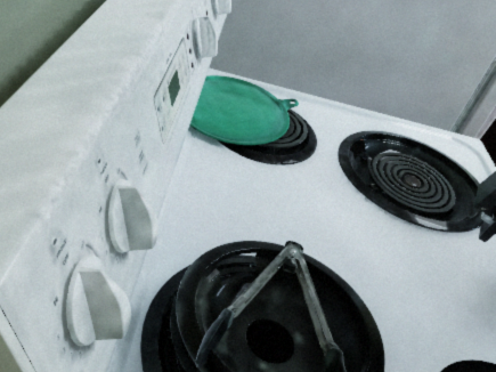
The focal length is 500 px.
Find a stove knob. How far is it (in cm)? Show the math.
Position in the image: (86, 314)
Edges: (98, 257), (98, 339)
Apparent size = 339 - 257 = 82 px
Actual size ~ 4.6 cm
Distance from the camera = focal length * actual size / apparent size = 500 * 4.6 / 82 = 28.0 cm
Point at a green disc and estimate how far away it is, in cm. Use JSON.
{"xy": [225, 98], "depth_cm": 85.5}
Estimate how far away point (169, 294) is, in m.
0.52
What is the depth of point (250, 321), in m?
0.49
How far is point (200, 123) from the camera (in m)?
0.78
